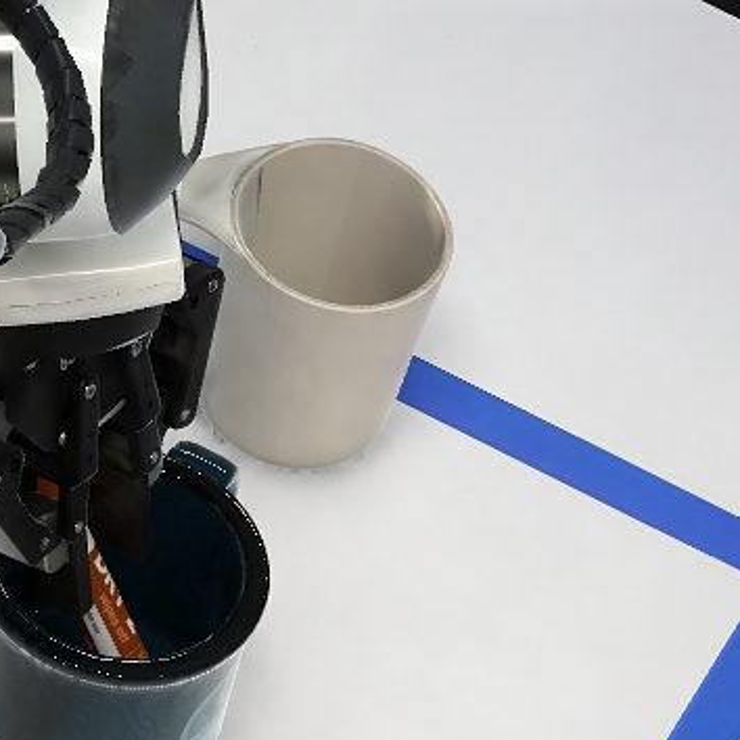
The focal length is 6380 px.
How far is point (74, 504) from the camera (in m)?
2.145
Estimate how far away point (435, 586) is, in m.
2.330
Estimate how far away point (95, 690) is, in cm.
216.7
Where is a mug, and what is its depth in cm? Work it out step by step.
Location: (354, 241)
Edges: (305, 138), (342, 461)
Apparent size = sqrt((342 - 305)^2 + (461 - 138)^2) = 325 px
True size: about 12.1 cm
Distance from the camera = focal length * true size / apparent size = 6380 * 12.1 / 325 = 237.5 cm
